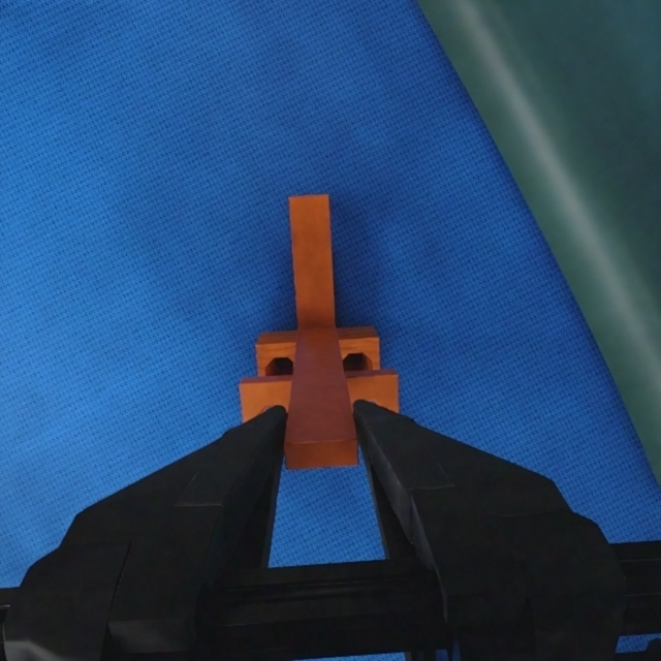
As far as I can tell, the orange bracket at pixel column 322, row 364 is 209 mm from the camera.
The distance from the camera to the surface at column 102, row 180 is 300 mm.
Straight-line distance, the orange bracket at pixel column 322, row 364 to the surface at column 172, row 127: 182 mm.
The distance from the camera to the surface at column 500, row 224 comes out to 303 mm.
